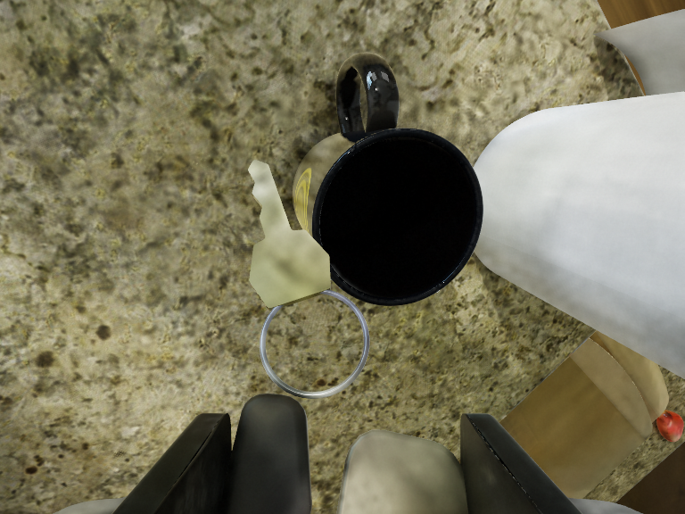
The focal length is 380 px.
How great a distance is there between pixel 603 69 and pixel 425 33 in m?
0.143

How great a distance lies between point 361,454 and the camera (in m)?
0.085

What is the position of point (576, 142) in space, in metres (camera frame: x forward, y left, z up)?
(0.199, -0.122, 0.060)

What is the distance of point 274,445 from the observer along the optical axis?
8.3 cm

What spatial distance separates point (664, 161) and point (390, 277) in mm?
130

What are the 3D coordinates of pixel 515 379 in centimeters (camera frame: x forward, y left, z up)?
(35.1, -16.0, -11.3)

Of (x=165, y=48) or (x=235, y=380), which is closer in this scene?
(x=165, y=48)

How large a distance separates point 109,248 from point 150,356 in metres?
0.081

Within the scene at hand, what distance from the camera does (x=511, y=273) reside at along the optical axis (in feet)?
0.841

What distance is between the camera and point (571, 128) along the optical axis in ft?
0.694

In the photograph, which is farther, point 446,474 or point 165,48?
point 165,48

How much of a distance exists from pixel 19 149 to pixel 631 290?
321 mm

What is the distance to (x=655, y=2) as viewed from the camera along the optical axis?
1293mm

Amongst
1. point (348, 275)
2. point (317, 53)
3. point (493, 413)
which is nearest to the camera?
point (348, 275)

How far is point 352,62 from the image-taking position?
0.182 meters

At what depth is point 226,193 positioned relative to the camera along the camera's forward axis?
0.249m

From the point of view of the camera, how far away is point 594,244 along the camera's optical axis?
17.4 centimetres
